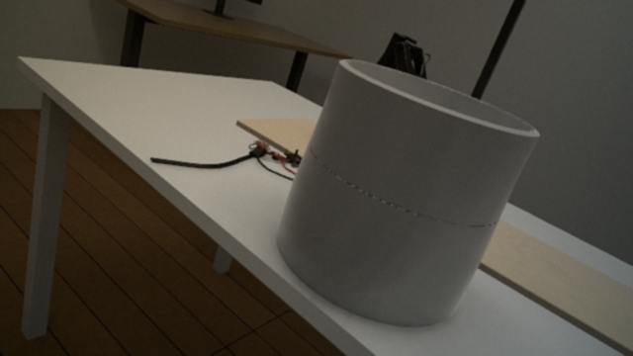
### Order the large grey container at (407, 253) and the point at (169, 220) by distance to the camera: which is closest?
The nearer one is the large grey container at (407, 253).

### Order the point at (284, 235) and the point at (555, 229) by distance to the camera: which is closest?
The nearer one is the point at (284, 235).

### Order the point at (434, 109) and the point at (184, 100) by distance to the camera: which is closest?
The nearer one is the point at (434, 109).

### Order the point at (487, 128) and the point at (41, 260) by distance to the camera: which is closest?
The nearer one is the point at (487, 128).

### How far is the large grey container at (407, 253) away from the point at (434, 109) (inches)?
About 5.8 inches.

